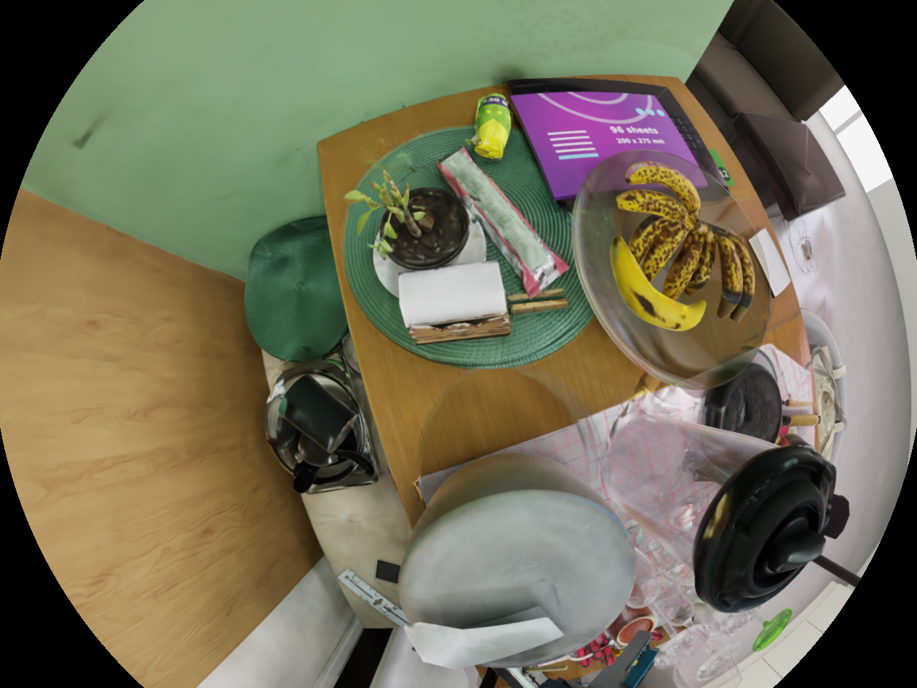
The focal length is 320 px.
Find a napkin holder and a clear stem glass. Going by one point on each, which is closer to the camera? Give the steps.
Napkin holder: at (425, 306), depth ≈ 33.7 cm
Clear stem glass: at (638, 596), depth ≈ 25.1 cm
Compare the depths: 25.1 < 33.7
Closer to the camera: clear stem glass
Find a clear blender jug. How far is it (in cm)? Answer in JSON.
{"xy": [662, 481], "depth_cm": 23.0}
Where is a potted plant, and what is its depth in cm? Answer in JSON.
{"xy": [440, 234], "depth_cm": 34.1}
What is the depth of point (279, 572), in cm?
55.5
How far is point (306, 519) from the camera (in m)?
0.76
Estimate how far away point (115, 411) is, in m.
0.31
